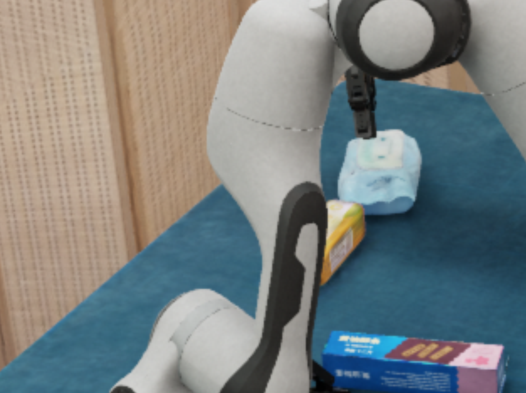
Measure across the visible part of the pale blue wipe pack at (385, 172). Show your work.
True size ≈ 11.7 cm
Edges: (341, 172), (420, 172)
Size in the image = 420 − 341 = 79 px
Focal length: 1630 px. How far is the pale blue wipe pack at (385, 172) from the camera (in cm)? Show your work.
Depth = focal length × true size / size in the image = 1630 × 11.7 / 79 = 241.4 cm
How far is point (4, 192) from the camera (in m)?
2.659
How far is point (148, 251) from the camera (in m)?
2.360
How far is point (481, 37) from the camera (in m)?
1.510
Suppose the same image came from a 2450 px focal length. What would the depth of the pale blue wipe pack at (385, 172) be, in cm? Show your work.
Depth = focal length × true size / size in the image = 2450 × 11.7 / 79 = 362.8 cm
